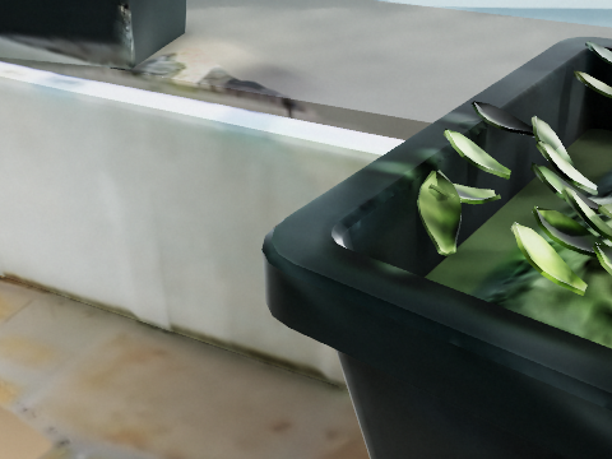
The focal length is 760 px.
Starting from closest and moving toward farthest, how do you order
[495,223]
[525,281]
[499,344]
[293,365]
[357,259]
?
[499,344]
[357,259]
[525,281]
[495,223]
[293,365]

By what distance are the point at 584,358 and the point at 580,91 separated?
0.14 m

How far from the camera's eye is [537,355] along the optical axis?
0.346ft

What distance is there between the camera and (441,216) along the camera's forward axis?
138 millimetres

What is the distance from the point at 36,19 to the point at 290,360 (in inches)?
17.59

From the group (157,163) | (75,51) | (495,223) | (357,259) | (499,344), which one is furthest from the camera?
(75,51)

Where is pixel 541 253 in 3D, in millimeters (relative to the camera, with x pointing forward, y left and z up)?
(129, -41, -4)

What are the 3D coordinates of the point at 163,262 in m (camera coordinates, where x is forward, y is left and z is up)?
(0.474, 0.088, -0.020)

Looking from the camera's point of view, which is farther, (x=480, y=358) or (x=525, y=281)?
(x=525, y=281)

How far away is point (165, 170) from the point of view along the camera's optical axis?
17.13 inches

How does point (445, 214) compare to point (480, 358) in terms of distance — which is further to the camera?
point (445, 214)

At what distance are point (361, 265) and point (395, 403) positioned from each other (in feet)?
0.10

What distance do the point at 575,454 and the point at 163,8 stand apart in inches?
28.38

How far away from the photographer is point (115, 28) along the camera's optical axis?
0.70 meters

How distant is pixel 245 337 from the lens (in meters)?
0.47

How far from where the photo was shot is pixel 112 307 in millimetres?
521

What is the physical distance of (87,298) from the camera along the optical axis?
0.53 m

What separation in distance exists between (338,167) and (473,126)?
205 millimetres

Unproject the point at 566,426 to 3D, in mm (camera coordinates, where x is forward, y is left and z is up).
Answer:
(104, -36, -27)

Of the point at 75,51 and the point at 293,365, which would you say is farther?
the point at 75,51

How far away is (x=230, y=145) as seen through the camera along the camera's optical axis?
404 mm

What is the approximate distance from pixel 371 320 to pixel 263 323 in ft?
1.13

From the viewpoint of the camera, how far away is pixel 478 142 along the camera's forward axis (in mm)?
176
